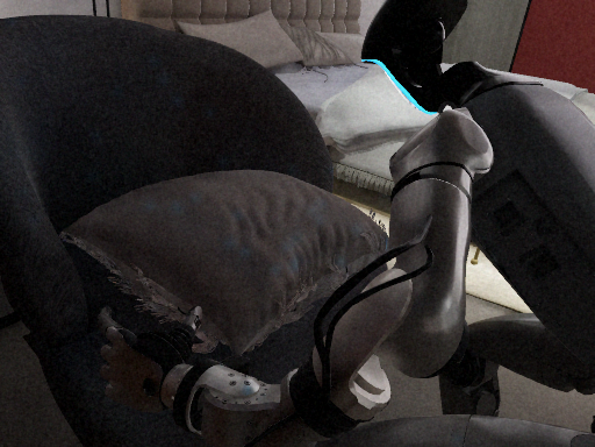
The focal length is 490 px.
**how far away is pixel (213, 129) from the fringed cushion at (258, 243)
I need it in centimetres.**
56.1 centimeters.

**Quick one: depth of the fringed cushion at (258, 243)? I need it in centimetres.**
69.4 centimeters.

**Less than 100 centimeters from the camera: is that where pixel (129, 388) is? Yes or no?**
Yes.

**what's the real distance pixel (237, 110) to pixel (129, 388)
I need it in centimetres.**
79.7 centimeters.

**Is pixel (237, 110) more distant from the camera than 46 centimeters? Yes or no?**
Yes.

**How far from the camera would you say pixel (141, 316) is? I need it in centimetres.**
78.2 centimeters.

